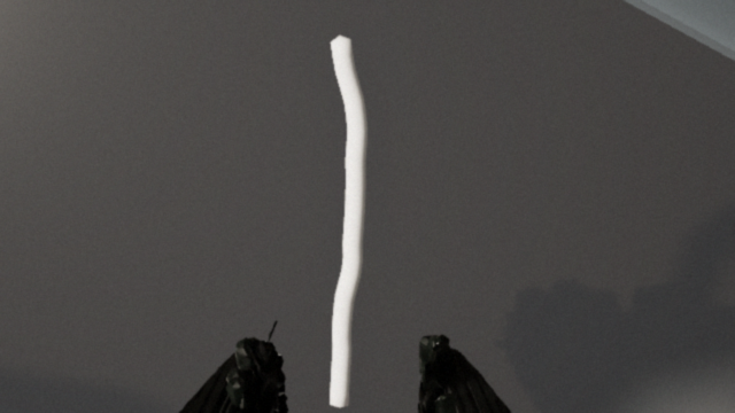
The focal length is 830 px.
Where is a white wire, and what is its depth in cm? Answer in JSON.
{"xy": [350, 257], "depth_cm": 12.2}
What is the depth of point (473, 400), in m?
0.08
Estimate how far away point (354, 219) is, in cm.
12.1
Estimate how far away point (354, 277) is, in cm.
12.3
